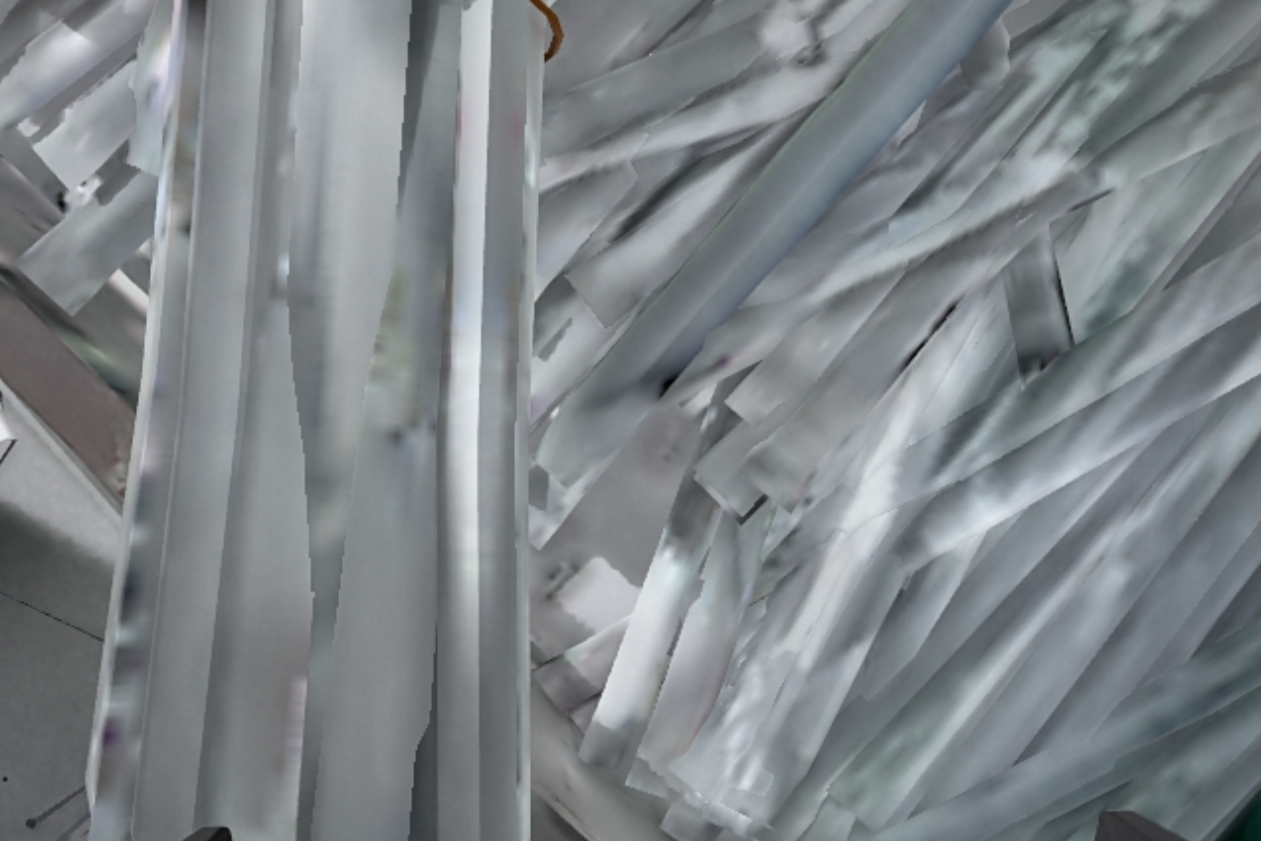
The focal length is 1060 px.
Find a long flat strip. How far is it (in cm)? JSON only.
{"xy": [844, 115], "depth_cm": 34.0}
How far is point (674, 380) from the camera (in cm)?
34.3
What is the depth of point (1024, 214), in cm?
34.2
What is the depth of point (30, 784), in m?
0.517
